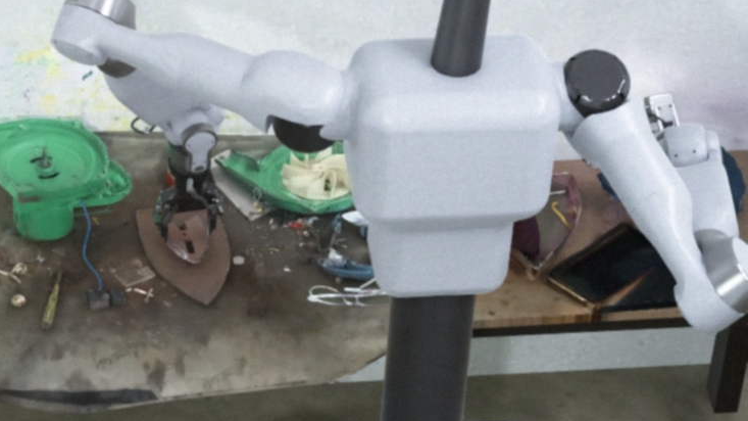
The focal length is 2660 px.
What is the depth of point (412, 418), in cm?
415.5
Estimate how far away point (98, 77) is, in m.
4.500
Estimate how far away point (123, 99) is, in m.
4.011
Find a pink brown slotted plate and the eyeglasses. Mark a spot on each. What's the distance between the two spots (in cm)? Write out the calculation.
Pink brown slotted plate: pixel (194, 235), depth: about 442.7 cm
Eyeglasses: pixel (376, 293), depth: about 433.0 cm
Difference across the image: about 31.3 cm
Depth difference = 442.7 - 433.0 = 9.7 cm
Straight-line distance = sqrt(difference across the image^2 + depth difference^2) = sqrt(31.3^2 + 9.7^2) = 32.8 cm
